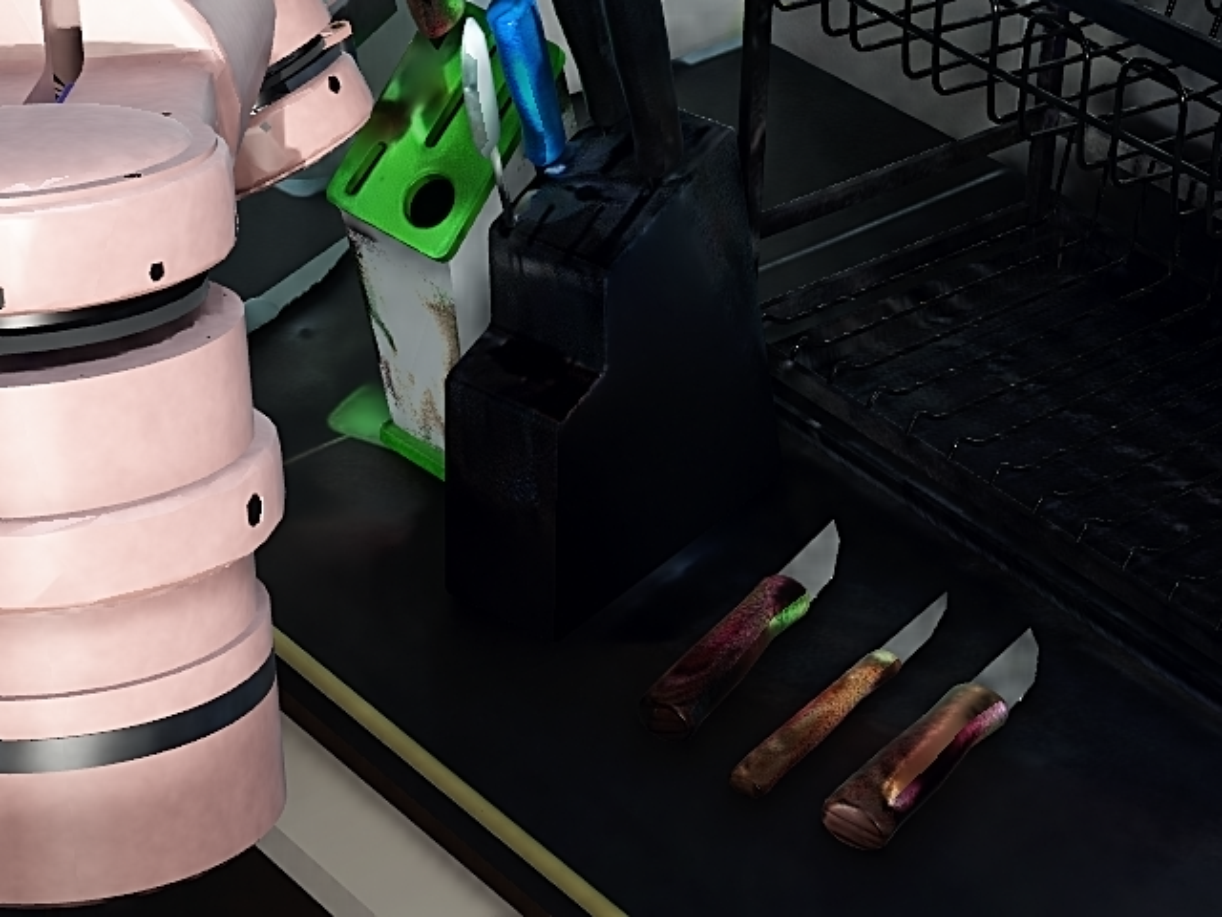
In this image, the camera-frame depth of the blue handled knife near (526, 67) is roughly 1.3m.
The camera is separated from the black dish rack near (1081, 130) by 1.3m.
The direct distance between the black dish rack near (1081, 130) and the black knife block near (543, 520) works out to 0.3m.
